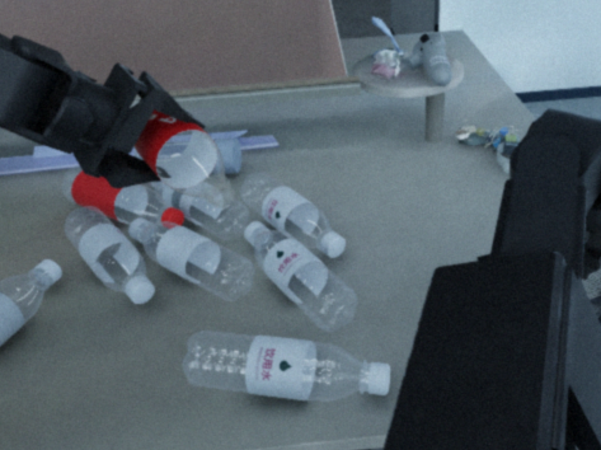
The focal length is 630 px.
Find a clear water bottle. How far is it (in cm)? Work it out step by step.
Location: (243, 354)
Endpoints: (184, 357), (368, 377)
Size in the image = √((368 − 184)² + (377 − 357)²) = 185 px
Real size ≈ 18.8 cm
Distance from the camera = focal length × real size / size in the image = 630 × 18.8 / 185 = 64.0 cm
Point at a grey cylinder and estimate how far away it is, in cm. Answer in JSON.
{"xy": [435, 69], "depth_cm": 98.1}
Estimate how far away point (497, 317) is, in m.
0.330
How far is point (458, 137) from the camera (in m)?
1.081
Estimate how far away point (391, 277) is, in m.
0.805
